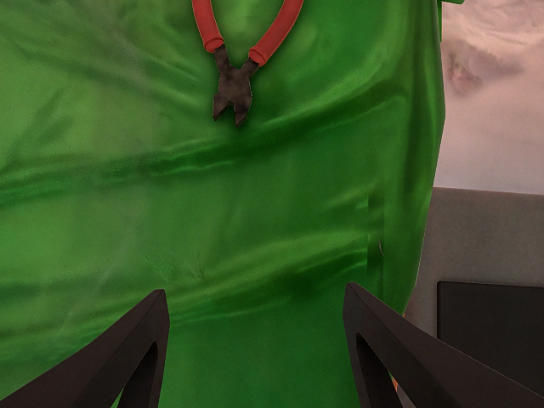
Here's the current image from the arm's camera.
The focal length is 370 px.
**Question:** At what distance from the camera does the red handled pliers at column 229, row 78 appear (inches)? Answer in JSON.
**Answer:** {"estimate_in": 12.2}

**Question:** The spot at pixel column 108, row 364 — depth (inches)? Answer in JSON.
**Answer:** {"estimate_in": 2.7}

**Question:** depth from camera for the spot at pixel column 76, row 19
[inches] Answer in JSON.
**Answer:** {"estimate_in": 12.7}

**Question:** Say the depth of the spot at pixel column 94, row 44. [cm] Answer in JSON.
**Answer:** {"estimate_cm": 32.0}

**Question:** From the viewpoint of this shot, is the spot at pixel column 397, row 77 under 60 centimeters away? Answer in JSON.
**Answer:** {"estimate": true}

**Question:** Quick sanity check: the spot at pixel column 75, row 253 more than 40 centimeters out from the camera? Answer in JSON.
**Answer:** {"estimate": false}

